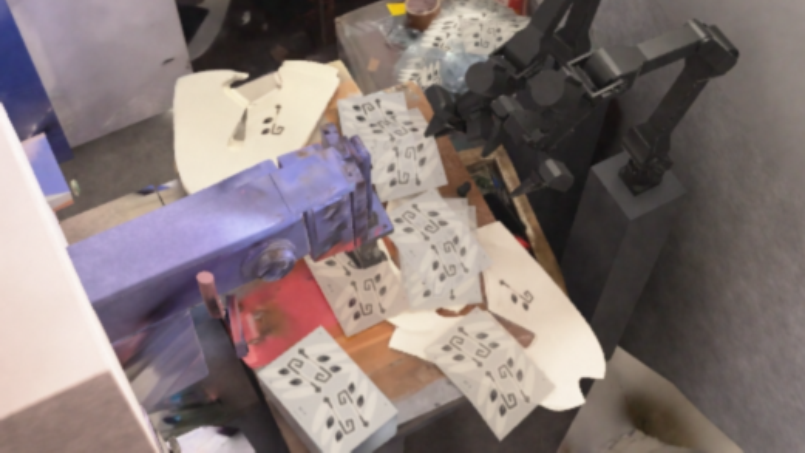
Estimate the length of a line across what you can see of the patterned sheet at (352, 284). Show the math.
Actual span ≈ 13.5 cm
Edge pixels: (326, 299), (389, 264)
Span in pixels = √((389 − 326)² + (299 − 264)²) = 72 px
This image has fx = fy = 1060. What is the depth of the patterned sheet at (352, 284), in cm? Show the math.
Depth = focal length × actual span / span in pixels = 1060 × 13.5 / 72 = 198.8 cm
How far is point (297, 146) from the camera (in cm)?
212.2
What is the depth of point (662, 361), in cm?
268.4
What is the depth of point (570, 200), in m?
2.545
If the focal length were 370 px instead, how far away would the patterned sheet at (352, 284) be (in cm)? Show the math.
Depth = focal length × actual span / span in pixels = 370 × 13.5 / 72 = 69.4 cm
